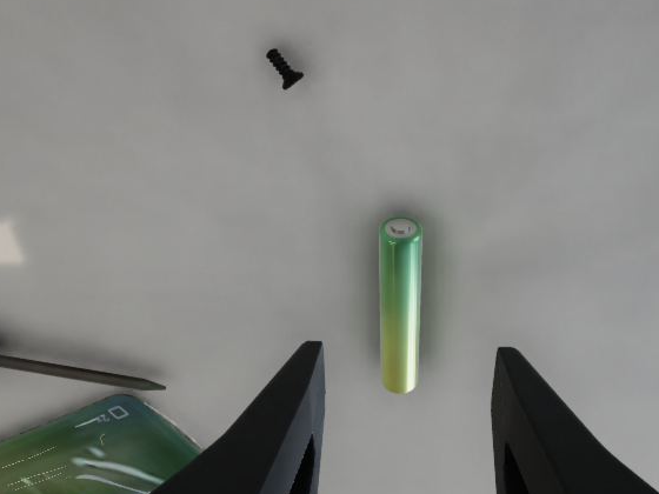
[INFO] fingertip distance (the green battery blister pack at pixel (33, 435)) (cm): 11
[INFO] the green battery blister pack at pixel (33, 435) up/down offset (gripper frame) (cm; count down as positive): 5
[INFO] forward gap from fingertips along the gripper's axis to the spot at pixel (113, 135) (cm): 2
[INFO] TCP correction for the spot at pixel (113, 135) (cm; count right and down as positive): [-5, -3]
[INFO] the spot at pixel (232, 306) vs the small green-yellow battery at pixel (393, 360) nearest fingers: small green-yellow battery at pixel (393, 360)
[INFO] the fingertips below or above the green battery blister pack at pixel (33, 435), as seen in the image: above
